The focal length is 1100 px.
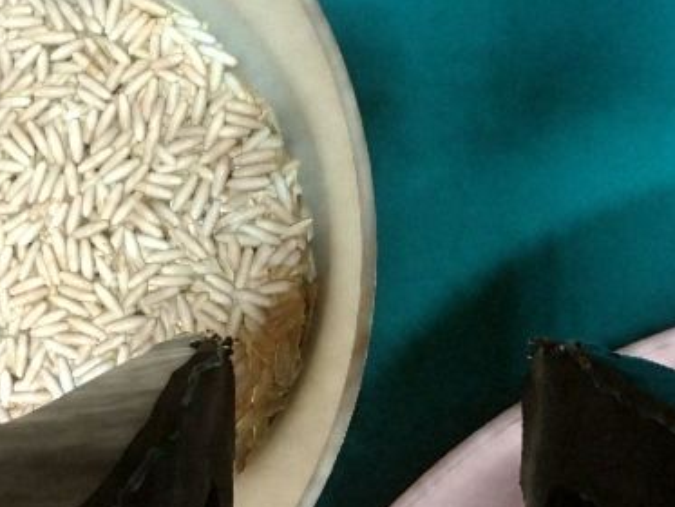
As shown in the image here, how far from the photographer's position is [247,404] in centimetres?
16.0

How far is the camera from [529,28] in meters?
0.162

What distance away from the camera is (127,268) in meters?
0.158

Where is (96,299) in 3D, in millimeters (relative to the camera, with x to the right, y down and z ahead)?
(-35, 7, 159)

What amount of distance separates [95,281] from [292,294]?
0.095 feet

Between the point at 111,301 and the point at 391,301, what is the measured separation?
41 millimetres

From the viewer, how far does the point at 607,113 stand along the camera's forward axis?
0.161 m

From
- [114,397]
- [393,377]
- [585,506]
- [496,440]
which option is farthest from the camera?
[393,377]

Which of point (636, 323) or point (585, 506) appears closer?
point (585, 506)

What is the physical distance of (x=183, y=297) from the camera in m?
0.158

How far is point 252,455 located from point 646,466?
10.3 centimetres

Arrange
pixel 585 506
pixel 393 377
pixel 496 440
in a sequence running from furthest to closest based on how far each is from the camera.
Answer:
1. pixel 393 377
2. pixel 496 440
3. pixel 585 506

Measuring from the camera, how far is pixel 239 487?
0.512ft

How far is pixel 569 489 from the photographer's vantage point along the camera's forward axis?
8.0 centimetres

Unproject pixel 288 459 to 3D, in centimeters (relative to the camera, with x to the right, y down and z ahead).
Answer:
(-0.6, 2.6, 14.0)

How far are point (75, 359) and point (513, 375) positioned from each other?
6.4cm

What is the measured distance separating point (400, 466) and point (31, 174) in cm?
7.0

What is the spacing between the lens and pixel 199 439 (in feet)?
0.223

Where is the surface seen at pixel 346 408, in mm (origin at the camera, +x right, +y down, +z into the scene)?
(1, 16, 118)

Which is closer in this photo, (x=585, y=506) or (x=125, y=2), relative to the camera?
(x=585, y=506)

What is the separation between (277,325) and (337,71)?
0.051 meters

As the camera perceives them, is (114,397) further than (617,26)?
No

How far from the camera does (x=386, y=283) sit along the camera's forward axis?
0.545 ft
